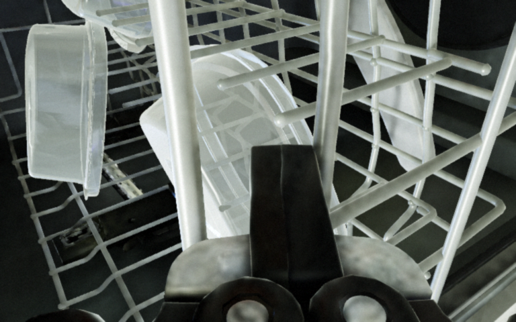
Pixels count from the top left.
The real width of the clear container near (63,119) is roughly 63 millimeters.
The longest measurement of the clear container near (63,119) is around 143 millimeters.
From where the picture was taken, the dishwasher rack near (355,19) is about 249 millimeters away.
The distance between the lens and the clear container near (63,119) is 333 millimeters.
